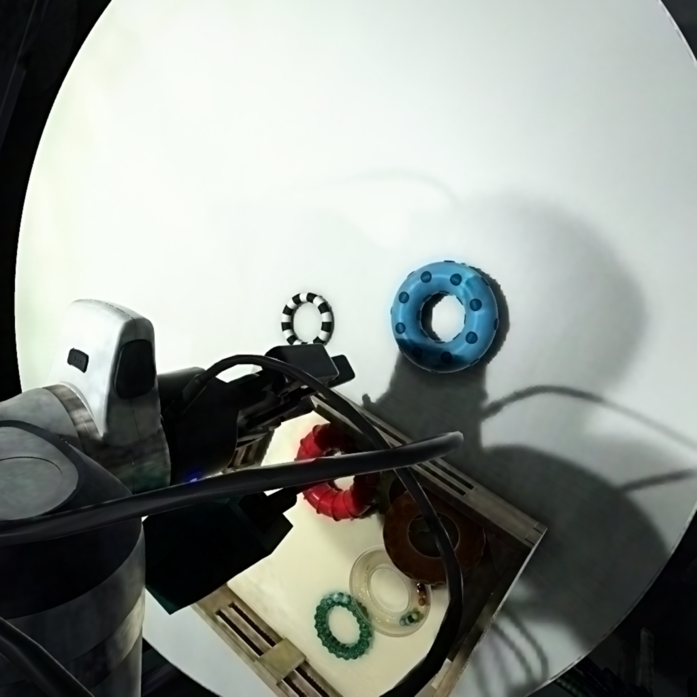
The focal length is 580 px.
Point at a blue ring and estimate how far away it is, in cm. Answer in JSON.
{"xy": [476, 303], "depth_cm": 48.3}
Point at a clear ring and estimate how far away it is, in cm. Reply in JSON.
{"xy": [393, 621], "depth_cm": 53.9}
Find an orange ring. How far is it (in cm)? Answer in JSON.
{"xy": [399, 541], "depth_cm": 50.8}
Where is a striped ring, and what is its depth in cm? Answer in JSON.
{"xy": [316, 301], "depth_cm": 58.9}
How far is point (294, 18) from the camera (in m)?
0.604
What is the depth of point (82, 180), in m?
0.790
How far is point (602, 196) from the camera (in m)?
0.459
